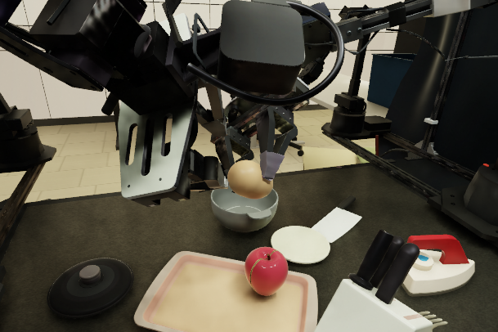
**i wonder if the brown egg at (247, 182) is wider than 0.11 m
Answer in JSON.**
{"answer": false}

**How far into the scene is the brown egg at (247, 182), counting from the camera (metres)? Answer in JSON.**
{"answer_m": 0.349}

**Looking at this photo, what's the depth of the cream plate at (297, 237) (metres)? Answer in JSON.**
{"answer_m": 0.578}

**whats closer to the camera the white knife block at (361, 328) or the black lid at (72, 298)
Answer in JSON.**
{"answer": "white knife block"}

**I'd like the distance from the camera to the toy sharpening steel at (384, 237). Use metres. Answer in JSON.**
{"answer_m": 0.299}

